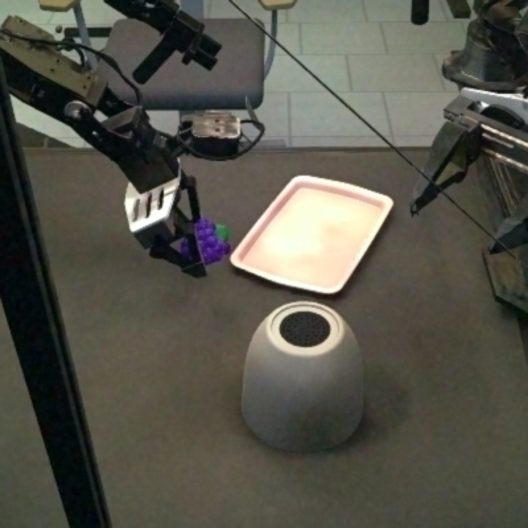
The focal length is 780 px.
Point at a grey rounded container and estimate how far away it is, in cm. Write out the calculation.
Position in the image: (325, 361)
Edge pixels: (302, 300), (302, 452)
Size in the image = 452 − 300 = 152 px
True size ≈ 14.6 cm
Depth = focal length × true size / size in the image = 780 × 14.6 / 152 = 74.9 cm
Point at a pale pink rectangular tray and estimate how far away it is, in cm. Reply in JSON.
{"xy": [312, 247], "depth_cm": 99.7}
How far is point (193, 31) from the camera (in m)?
1.237
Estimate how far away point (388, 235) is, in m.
1.018
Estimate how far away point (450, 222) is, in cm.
103.8
